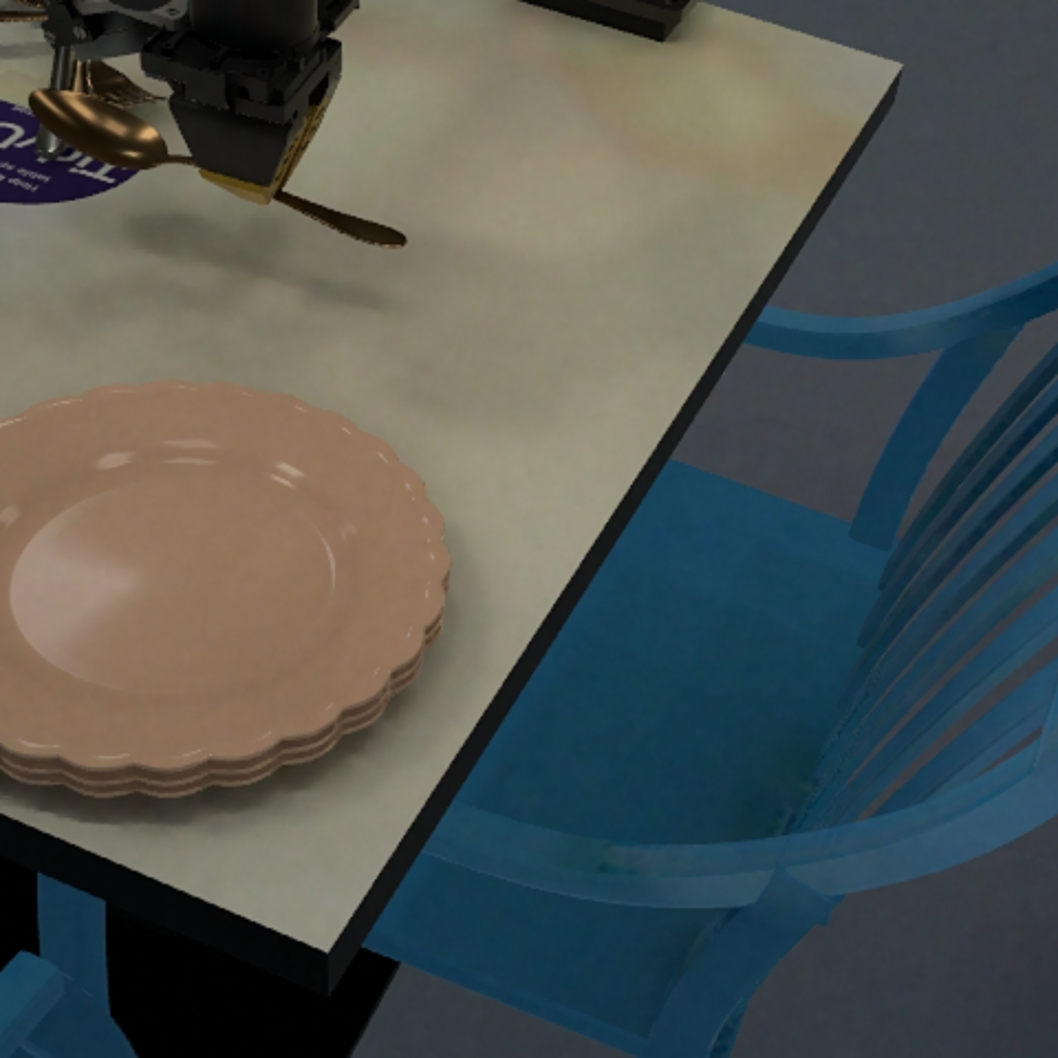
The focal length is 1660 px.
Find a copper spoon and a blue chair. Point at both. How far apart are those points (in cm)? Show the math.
Copper spoon: pixel (58, 109), depth ~ 84.1 cm
Blue chair: pixel (684, 900), depth ~ 77.3 cm
Gap across the image ~ 50.1 cm
Depth gap = 84.1 - 77.3 = 6.8 cm
Straight-line distance = sqrt(gap across the image**2 + depth gap**2) = sqrt(50.1**2 + 6.8**2) = 50.6 cm
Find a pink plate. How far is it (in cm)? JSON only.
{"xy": [276, 624], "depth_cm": 67.7}
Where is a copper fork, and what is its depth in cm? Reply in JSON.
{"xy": [100, 82], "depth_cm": 97.9}
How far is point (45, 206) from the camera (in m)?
0.888
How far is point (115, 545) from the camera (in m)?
0.695
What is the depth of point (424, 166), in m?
0.972
